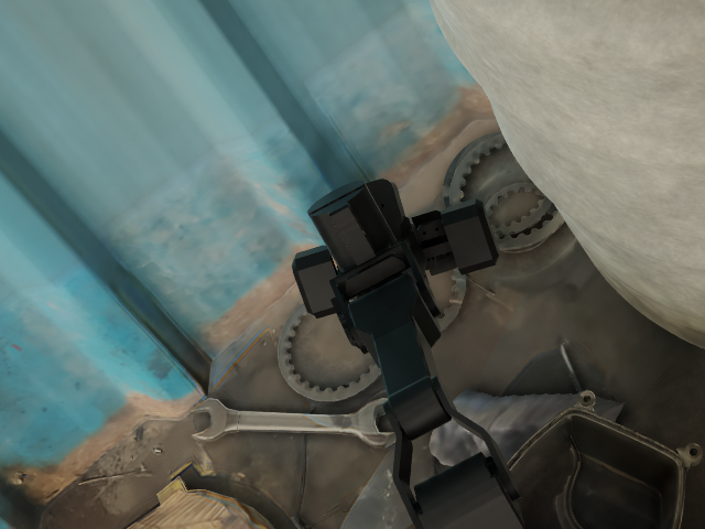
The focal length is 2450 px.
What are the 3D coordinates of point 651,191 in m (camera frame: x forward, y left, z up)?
(1.905, -0.232, 0.057)

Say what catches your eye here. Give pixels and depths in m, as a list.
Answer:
- toothed metal ring (316, 389): 2.354 m
- small toothed steel ring (502, 193): 2.384 m
- silver open-end wrench (218, 428): 2.366 m

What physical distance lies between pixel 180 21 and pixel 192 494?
50.1 cm

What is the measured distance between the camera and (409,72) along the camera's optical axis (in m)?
2.321

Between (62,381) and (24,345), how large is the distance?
0.078 metres

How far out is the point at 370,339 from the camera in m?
2.066

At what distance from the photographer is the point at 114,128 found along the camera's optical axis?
2121 millimetres

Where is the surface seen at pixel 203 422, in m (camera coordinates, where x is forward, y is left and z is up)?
(2.384, 0.145, -0.154)

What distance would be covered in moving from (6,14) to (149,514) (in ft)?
1.893

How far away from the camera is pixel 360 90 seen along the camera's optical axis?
7.530ft

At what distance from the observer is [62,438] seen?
2.341m

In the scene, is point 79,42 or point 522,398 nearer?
point 79,42

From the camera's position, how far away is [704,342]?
2180 mm

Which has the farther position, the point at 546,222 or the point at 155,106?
the point at 546,222

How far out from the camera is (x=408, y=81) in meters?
2.326

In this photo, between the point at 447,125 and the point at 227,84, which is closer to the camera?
the point at 227,84

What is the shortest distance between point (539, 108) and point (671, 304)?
1.090ft

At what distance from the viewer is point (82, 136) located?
210.1cm
